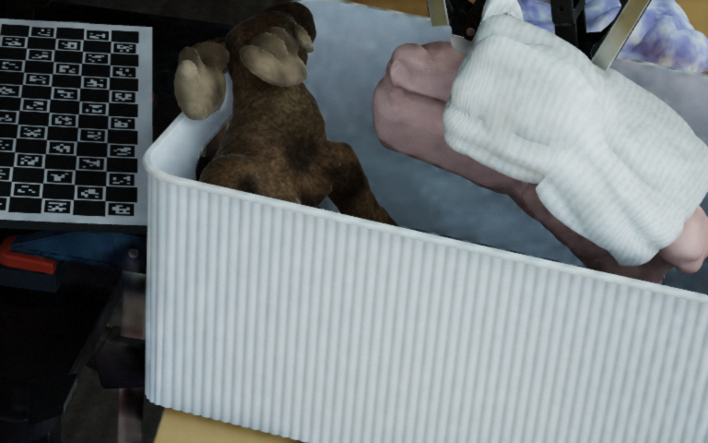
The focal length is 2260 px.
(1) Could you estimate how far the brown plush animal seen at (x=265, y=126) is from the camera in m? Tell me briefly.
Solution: Depth: 1.32 m.
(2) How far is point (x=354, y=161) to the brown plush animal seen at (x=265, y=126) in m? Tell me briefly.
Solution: 0.06 m or so.
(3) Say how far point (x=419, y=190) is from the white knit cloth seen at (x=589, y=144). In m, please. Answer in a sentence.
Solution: It's about 0.33 m.
